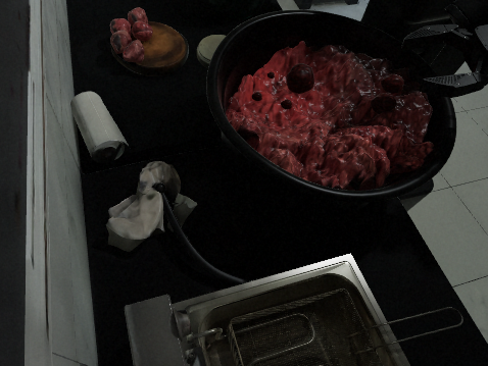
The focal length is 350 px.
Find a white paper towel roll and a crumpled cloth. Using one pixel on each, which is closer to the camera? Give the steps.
White paper towel roll: pixel (94, 114), depth ≈ 90.3 cm
Crumpled cloth: pixel (122, 225), depth ≈ 76.7 cm
Depths: 76.7 < 90.3
Closer to the camera: crumpled cloth
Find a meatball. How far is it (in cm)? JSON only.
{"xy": [131, 50], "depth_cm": 104.7}
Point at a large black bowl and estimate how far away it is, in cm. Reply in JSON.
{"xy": [303, 204], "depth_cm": 77.1}
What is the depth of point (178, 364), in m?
0.47
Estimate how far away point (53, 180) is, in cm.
60.5
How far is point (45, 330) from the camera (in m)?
0.40
